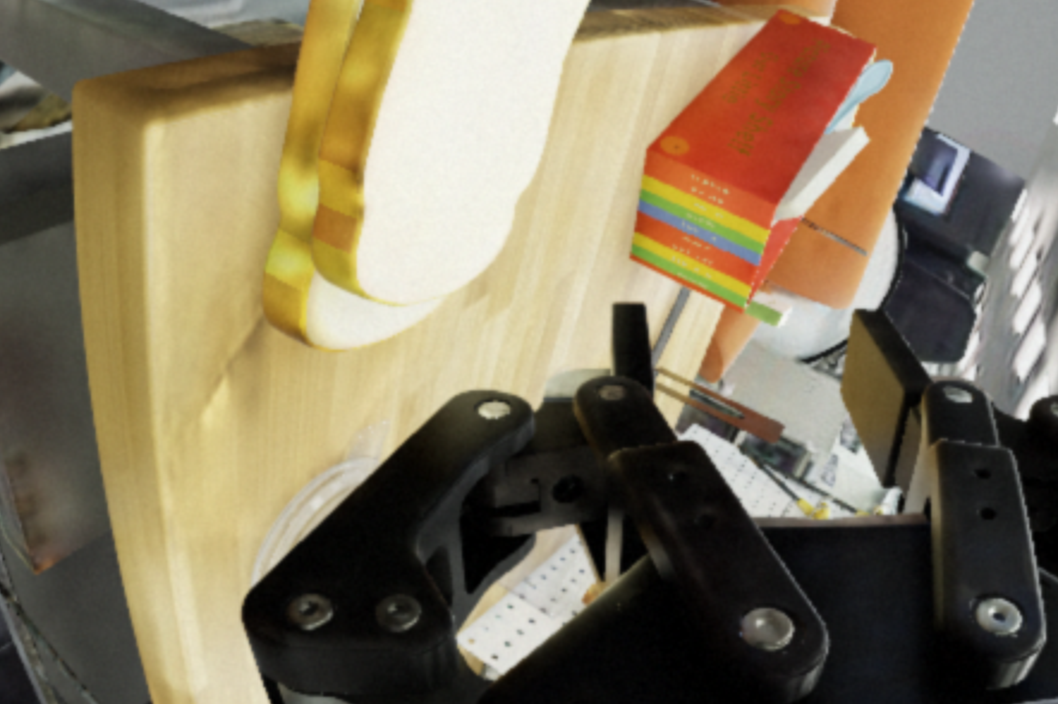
is the red box at <774, 108> thinner than 20cm across Yes.
